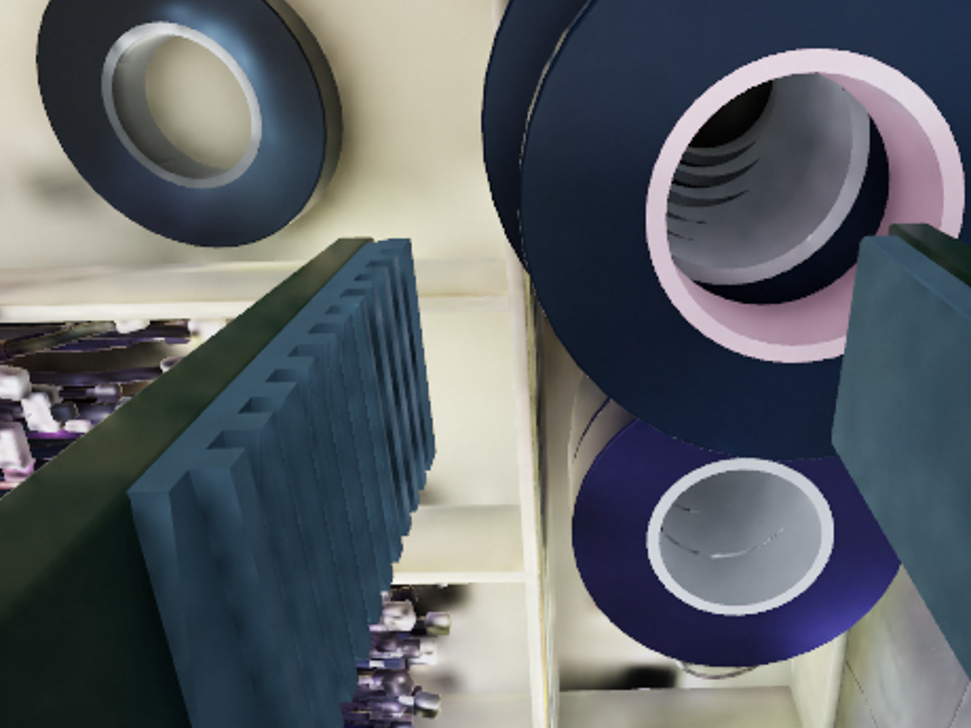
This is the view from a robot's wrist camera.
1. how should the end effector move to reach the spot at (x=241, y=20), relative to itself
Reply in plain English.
The spot at (x=241, y=20) is 9.6 cm left, 3.0 cm up and 15.6 cm forward.
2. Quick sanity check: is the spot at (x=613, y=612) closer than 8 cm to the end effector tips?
No.
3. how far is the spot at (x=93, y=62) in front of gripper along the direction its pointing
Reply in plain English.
Looks like 15.6 cm.
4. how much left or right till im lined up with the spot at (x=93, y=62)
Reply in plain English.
Approximately 13.8 cm left.
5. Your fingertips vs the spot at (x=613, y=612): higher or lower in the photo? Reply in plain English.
In the photo, the fingertips appear higher than the spot at (x=613, y=612).
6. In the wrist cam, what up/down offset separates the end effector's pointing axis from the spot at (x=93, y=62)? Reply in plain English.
Go 1.9 cm up.
